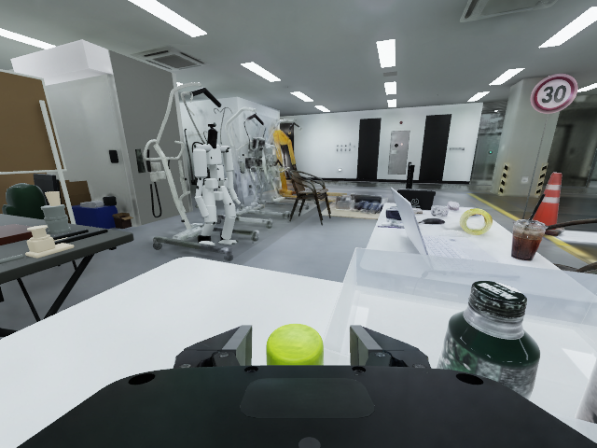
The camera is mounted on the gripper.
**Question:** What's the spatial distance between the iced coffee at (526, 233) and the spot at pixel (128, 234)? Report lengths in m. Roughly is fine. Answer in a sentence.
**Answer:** Measured point to point, the iced coffee at (526, 233) and the spot at pixel (128, 234) are 1.52 metres apart.

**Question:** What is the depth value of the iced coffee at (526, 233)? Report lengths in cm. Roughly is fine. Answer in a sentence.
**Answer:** Measured from the camera, the iced coffee at (526, 233) is 82 centimetres away.

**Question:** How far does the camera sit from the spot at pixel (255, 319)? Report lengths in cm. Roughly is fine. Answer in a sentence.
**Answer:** The camera sees the spot at pixel (255, 319) at a depth of 39 centimetres.

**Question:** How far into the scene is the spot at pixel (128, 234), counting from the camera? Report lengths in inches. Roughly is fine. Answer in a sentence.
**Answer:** Looking through the camera, the spot at pixel (128, 234) is about 43 inches away.

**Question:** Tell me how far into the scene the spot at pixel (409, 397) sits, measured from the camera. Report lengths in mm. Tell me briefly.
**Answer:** The spot at pixel (409, 397) sits 45 millimetres from the camera.

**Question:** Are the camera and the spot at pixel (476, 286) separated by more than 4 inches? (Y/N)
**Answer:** Y

